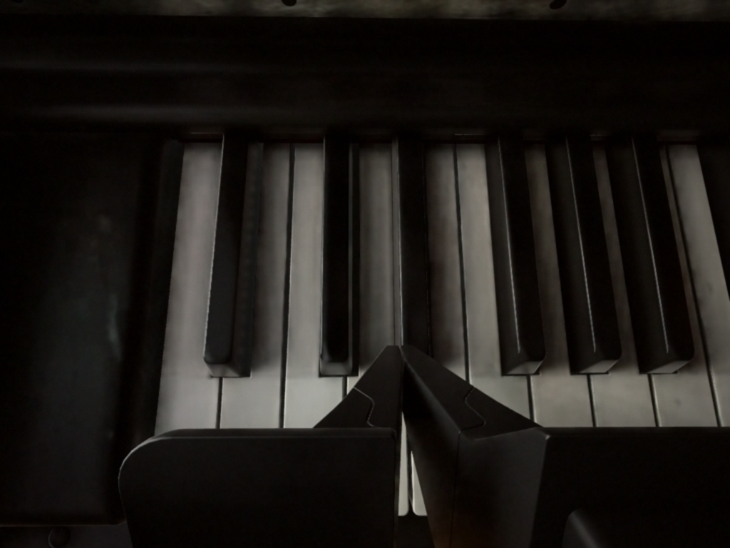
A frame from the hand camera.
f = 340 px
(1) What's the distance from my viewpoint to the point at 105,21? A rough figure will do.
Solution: about 11 cm
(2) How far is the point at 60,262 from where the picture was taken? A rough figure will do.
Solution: about 13 cm
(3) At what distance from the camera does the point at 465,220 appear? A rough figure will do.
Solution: about 14 cm
